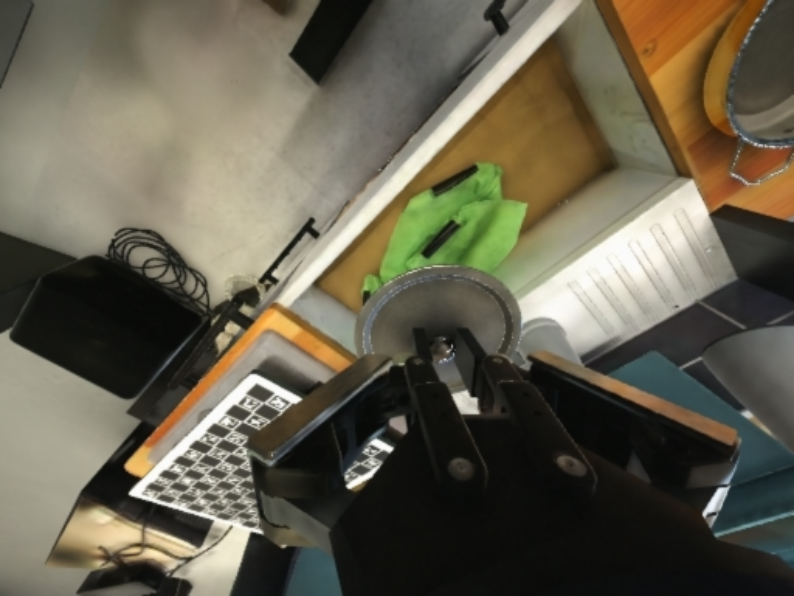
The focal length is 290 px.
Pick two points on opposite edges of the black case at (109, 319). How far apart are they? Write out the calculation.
Actual size ~ 36.5 cm
Opposite edges: (79, 376), (135, 273)
Size in the image = sqrt((135 - 79)**2 + (376 - 273)**2) = 117 px
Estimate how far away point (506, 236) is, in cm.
27.9
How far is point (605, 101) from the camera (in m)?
0.24
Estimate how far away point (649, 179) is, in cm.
25.1
